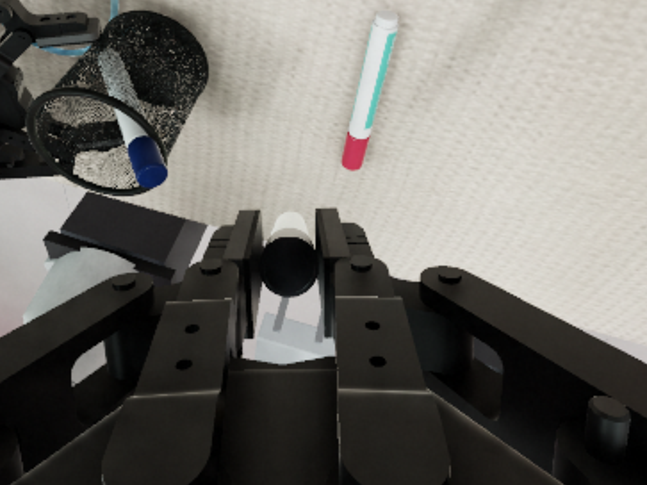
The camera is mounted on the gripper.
[request] Let me know the depth of the black mesh pen cup located at <150, 52>. Report lengths in centimetres. No need to be exact.
[reply] The depth is 29 centimetres.
[request] How much distance lies between the black mesh pen cup located at <150, 52> and the white marker located at <362, 102>, point to point? Report lengths in centimetres. No need to be exact.
[reply] That's roughly 15 centimetres.
[request] Need depth of pixel <373, 411> from the camera. Report lengths in centimetres. No need to be exact.
[reply] About 7 centimetres from the camera.
[request] What distance is the white marker located at <362, 102> from the camera at? Report lengths in centimetres. No need to be exact.
[reply] 34 centimetres, roughly.
[request] Give the depth of pixel <549, 423> relative to the camera. Report lengths in centimetres. No need to be exact.
[reply] The depth is 9 centimetres.
[request] Distance between pixel <405, 346> and pixel <241, 460> please
Report lengths in centimetres. No need to be exact.
[reply] roughly 3 centimetres
[request] how far away is pixel <612, 434> from the camera in this shot
Report lengths in centimetres. No need to be exact.
[reply] Pixel <612, 434> sits about 8 centimetres away.
[request] What's the distance from my viewpoint to pixel <100, 200>? Report lengths in centimetres. No need to be exact.
[reply] 64 centimetres from the camera.
